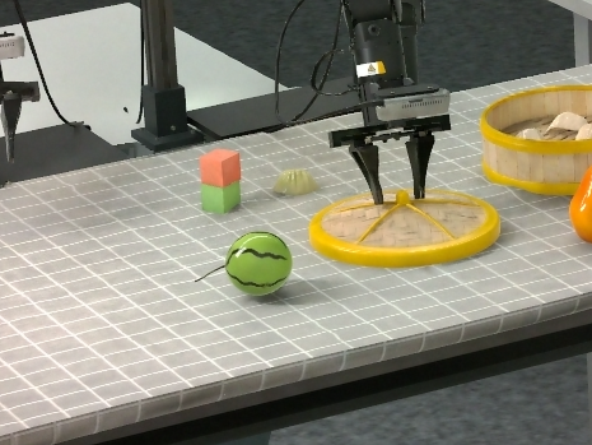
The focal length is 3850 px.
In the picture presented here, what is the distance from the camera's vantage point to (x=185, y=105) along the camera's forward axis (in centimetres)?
494.1

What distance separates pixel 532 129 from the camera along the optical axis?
468.1 cm

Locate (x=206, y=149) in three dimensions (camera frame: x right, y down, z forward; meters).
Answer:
(-0.112, -0.091, 4.838)

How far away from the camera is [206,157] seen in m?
4.605

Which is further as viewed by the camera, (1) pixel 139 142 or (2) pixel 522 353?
(1) pixel 139 142

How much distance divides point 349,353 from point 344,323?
16.6 centimetres

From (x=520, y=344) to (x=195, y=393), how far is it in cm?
38.9

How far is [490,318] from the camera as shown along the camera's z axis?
4157 mm

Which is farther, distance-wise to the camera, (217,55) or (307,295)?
(217,55)

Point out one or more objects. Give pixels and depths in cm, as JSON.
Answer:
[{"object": "green watermelon", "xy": [262, 262], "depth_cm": 430.3}, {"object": "yellow rimmed bamboo steamer lid", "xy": [374, 244], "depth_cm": 442.6}, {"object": "orange cube block", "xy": [225, 171], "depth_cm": 459.8}, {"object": "green cube block", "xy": [210, 199], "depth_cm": 461.7}]

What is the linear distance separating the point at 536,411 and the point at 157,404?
1977mm

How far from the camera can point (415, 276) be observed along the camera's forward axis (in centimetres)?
437.8

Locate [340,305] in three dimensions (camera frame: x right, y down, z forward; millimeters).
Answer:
(50, 92, 4306)

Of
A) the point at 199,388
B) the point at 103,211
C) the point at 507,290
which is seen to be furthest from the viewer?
the point at 103,211

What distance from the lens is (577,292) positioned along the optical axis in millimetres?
4298

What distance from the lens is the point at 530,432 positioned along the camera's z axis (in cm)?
583.5

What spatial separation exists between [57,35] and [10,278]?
3.366 ft

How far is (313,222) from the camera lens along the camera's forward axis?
451.6cm
